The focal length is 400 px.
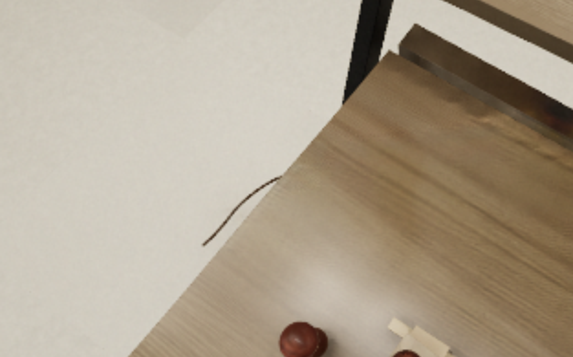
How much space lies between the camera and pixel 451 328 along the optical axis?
0.290 m

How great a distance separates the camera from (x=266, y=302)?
34.5 cm

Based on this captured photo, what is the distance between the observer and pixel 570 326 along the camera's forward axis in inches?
10.27

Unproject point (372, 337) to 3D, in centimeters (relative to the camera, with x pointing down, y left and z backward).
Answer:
(13.1, -7.0, -30.6)

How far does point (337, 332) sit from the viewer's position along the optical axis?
1.040 ft

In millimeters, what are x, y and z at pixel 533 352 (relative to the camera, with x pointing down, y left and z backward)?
(139, -194, -262)

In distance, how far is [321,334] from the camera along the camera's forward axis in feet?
1.001

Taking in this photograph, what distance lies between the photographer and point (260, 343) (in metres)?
0.332

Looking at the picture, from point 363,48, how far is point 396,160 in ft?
0.410

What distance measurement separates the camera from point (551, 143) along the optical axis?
33.1cm

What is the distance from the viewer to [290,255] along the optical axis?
14.08 inches
